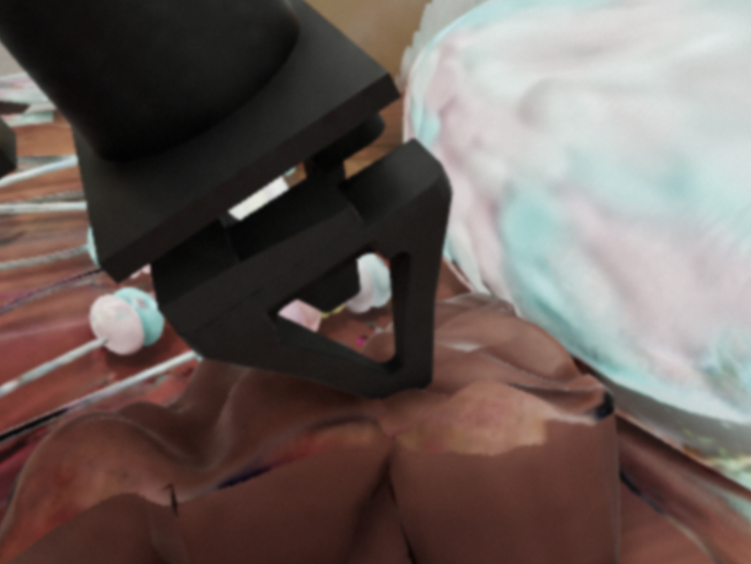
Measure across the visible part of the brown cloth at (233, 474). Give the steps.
Physical size ≈ 17.6 cm
Endpoints: (10, 490), (617, 448)
Size in the image = √((617 − 10)² + (490 − 448)²) = 608 px
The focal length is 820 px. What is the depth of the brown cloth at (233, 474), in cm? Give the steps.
Depth = focal length × physical size / size in the image = 820 × 17.6 / 608 = 23.7 cm
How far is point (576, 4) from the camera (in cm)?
36.9
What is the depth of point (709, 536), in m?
0.273
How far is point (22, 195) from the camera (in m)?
0.469
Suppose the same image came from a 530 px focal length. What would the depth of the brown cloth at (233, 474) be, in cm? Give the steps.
Depth = focal length × physical size / size in the image = 530 × 17.6 / 608 = 15.3 cm
